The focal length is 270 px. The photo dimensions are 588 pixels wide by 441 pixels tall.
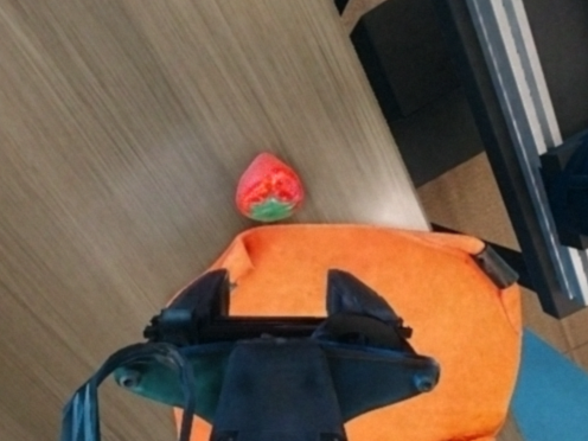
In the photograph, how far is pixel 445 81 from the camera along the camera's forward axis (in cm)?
46.9

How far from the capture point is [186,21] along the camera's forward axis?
0.170 metres

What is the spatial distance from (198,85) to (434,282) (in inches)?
8.79

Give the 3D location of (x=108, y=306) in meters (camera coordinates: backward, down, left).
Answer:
(-0.197, 0.068, 0.147)

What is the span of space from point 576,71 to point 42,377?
1.682ft

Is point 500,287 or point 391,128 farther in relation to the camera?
point 391,128

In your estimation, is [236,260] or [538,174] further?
[538,174]

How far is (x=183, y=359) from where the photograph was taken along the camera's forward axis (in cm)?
6.1

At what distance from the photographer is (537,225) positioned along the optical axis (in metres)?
0.273

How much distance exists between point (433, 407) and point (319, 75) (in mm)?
288

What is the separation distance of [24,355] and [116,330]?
0.080 meters

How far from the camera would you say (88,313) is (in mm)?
197

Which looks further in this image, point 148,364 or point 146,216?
point 146,216

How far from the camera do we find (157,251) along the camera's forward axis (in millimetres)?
194

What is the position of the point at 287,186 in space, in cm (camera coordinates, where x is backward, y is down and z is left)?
(-15.6, -1.9, 0.5)

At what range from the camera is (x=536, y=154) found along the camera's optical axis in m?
0.234

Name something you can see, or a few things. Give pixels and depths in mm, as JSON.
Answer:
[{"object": "red strawberry", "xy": [267, 185], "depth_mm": 151}]

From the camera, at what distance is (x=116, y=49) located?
0.551 feet
